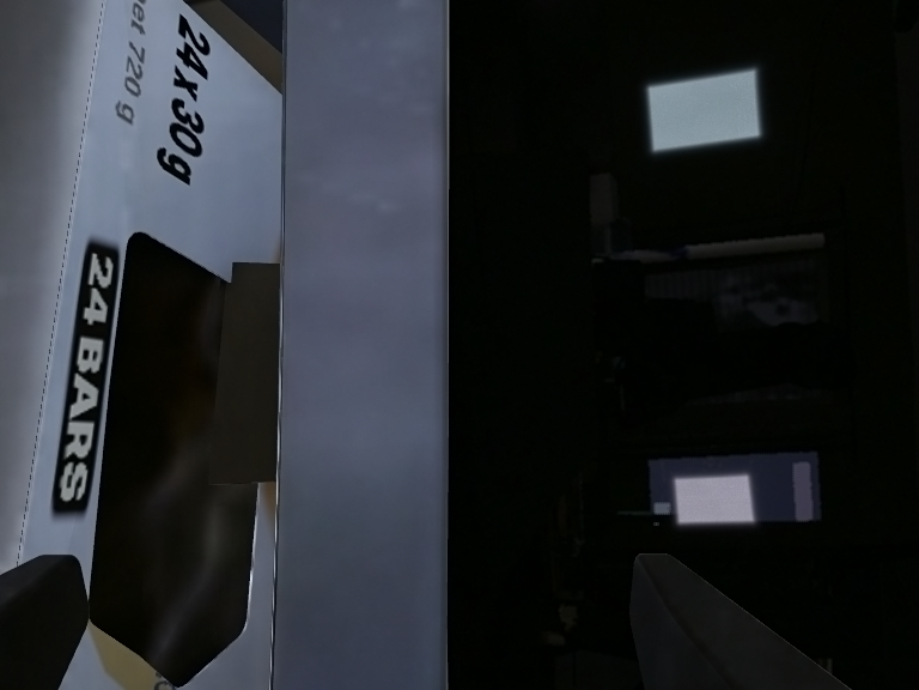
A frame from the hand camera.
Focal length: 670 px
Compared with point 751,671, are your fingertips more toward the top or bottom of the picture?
Top

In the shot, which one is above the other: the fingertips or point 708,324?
Point 708,324

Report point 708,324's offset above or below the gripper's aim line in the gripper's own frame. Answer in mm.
Down by 52 millimeters

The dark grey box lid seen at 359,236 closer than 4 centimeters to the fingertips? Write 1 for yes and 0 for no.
0

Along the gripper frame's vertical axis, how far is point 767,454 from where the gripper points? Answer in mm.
Down by 122 millimeters

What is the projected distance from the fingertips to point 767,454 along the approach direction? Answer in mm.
268 millimeters

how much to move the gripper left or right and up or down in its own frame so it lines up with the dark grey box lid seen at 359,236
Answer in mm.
Left by 6 millimeters / up by 37 millimeters

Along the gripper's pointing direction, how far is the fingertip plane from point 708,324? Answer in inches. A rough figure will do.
11 inches

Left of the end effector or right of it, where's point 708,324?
Right

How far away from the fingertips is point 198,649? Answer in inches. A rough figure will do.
6 inches

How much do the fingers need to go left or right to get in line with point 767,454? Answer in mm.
Right by 187 millimeters

